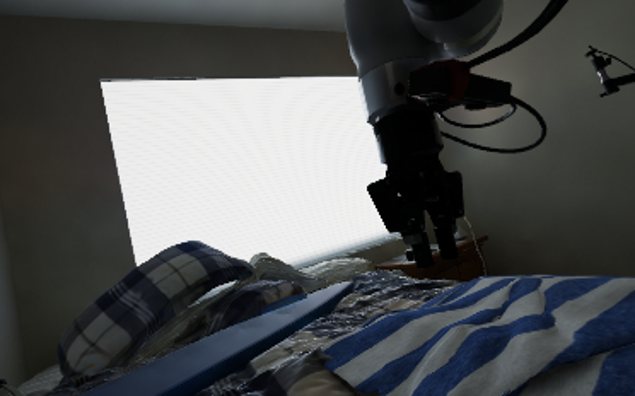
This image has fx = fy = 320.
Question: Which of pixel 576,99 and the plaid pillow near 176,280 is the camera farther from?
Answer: pixel 576,99

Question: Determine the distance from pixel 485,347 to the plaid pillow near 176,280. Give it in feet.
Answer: 3.5

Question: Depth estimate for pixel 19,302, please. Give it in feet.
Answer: 5.1

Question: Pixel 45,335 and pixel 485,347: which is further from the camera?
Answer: pixel 45,335

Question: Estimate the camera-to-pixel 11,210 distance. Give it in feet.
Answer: 5.3

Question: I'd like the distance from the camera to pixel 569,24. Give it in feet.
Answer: 4.9

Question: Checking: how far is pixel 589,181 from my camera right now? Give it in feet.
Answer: 5.1

